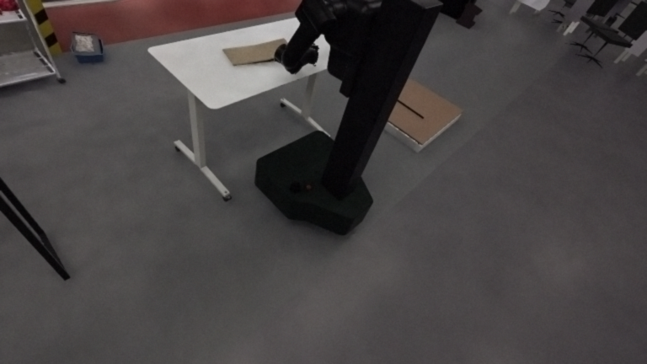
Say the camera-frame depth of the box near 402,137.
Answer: 2.94m
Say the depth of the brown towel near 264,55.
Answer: 1.86m
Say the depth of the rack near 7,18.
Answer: 2.12m
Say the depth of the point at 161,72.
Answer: 2.86m
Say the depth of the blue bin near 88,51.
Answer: 2.71m
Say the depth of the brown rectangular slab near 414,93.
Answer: 3.41m
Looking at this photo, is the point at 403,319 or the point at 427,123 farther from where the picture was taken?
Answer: the point at 427,123
